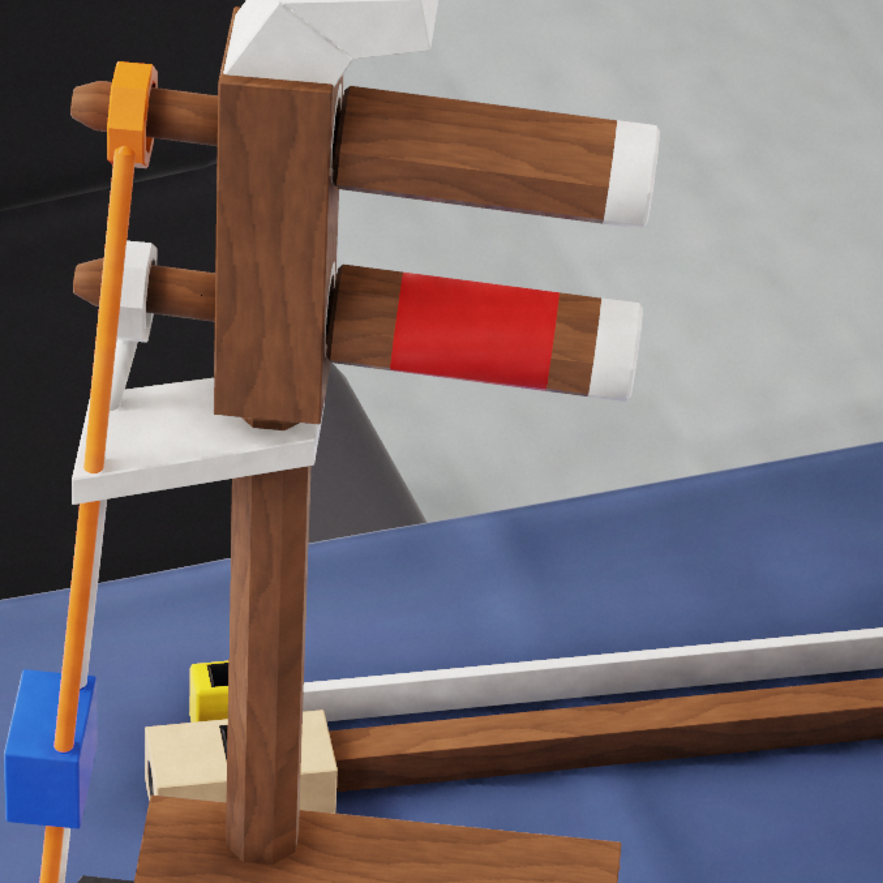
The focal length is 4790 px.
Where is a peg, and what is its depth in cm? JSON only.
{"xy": [428, 168], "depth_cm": 76.0}
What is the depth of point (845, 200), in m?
2.286
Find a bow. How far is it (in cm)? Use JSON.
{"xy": [518, 755], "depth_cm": 101.3}
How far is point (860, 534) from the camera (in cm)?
107.2
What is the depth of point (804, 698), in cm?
102.0
